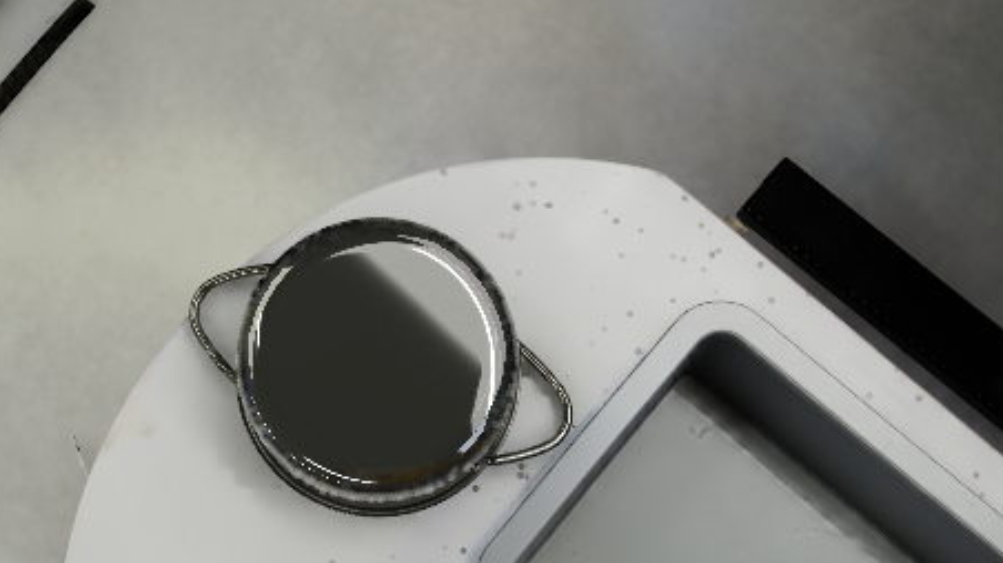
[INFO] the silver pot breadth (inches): 4.6
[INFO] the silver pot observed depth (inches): 19.4
